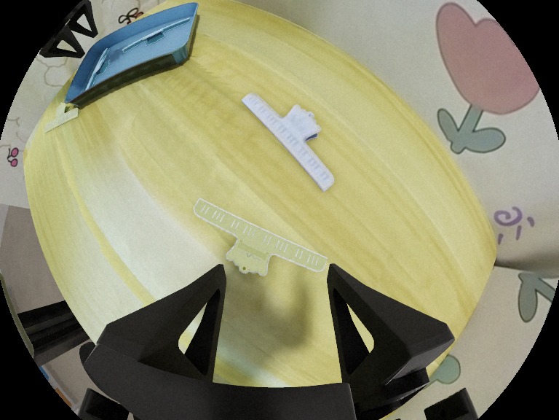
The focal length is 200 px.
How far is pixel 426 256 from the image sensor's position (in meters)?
0.210

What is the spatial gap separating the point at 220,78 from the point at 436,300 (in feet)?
1.425

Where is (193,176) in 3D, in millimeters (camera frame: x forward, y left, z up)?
(199, 92, 37)

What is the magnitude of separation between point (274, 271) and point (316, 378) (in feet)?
0.507

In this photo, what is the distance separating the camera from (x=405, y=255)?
0.207 meters

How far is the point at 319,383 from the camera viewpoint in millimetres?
180

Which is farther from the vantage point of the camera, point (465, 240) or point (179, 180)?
point (465, 240)

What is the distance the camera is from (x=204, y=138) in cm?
20.5

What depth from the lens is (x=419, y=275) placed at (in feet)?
0.676

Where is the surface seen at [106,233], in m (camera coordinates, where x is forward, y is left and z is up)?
(0.182, 0.217, -0.030)

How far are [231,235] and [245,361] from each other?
14.8cm

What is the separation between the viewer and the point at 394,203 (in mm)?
213

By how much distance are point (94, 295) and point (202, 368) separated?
24.3cm

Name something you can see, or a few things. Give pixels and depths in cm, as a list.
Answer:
- lilac bag clip (292, 125): 20.2 cm
- blue storage tray (143, 55): 21.2 cm
- blue bag clip (105, 66): 20.3 cm
- pale yellow bag clip (77, 111): 18.8 cm
- clear yellow bag clip (252, 241): 18.6 cm

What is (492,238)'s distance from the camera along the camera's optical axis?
0.747 ft

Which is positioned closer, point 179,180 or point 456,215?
point 179,180

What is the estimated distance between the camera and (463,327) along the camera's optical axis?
20.3 cm

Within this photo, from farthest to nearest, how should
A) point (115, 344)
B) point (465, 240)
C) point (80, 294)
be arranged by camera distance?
point (465, 240)
point (80, 294)
point (115, 344)
